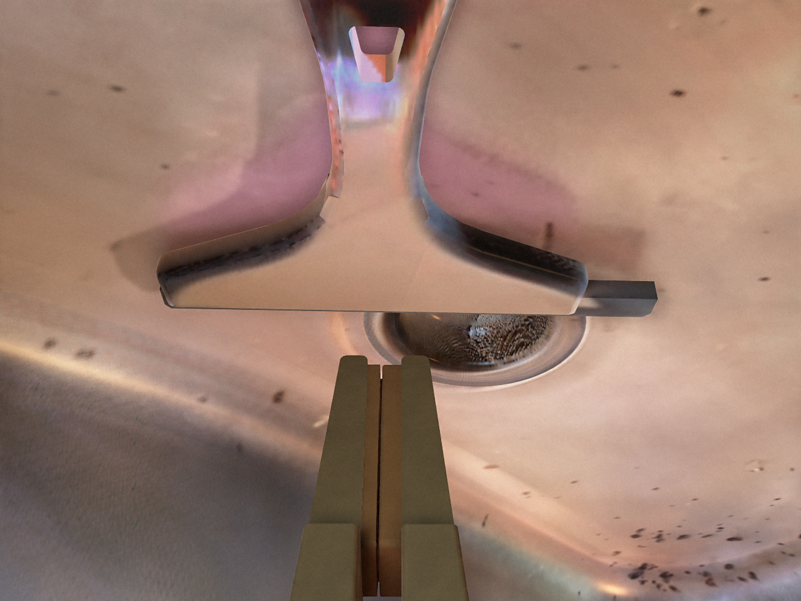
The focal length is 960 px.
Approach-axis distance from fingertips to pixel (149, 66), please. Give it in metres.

approximately 0.136 m

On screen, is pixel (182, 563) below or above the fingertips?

below

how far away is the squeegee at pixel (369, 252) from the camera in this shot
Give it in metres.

approximately 0.304 m

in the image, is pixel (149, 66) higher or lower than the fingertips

higher

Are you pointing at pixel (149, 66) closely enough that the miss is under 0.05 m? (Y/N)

N

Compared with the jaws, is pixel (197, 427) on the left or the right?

left

